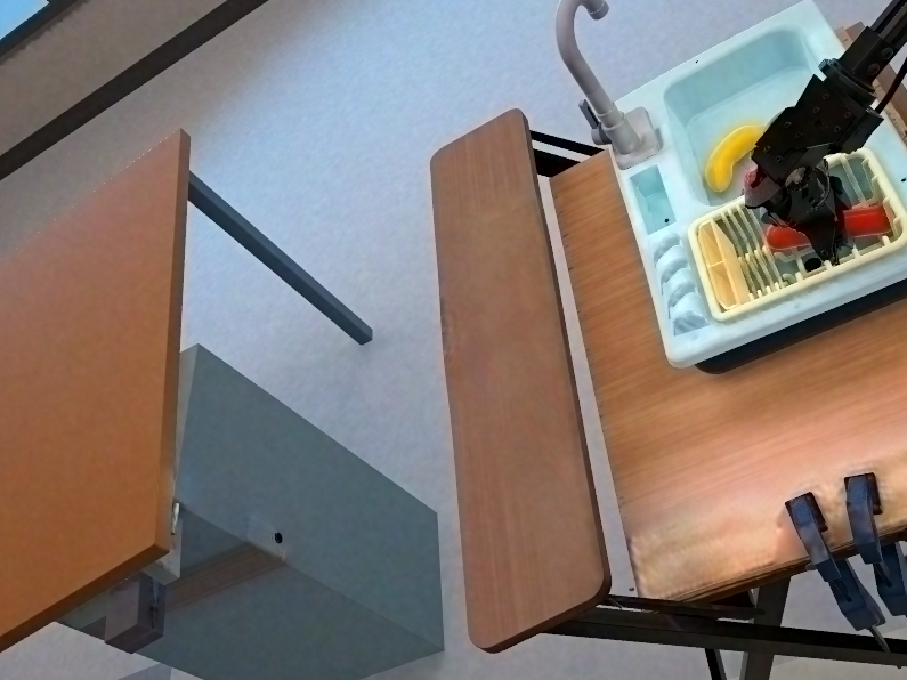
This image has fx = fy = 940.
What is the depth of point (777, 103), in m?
1.03
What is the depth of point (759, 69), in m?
1.05
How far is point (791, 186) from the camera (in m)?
0.72
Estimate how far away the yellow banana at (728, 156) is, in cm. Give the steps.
True size ≈ 8.0 cm
Opposite edges: (709, 184), (750, 125)
Size in the image = √((750 − 709)² + (184 − 125)²) = 72 px
Depth = focal length × true size ÷ size in the image = 940 × 8.0 ÷ 72 = 104.4 cm
